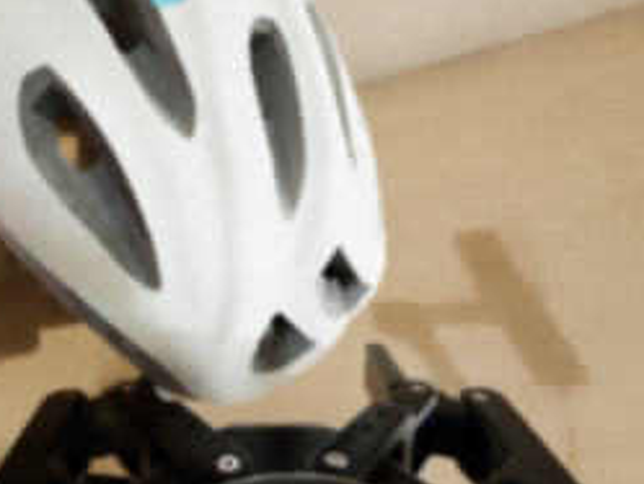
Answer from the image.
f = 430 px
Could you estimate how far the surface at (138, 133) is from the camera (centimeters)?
around 11 centimeters
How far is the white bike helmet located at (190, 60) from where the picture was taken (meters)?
around 0.11 meters
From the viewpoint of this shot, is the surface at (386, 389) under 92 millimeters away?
no
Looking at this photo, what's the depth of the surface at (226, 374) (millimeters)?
around 138 millimeters
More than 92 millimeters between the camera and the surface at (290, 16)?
yes
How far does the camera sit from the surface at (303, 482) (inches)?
around 3 inches
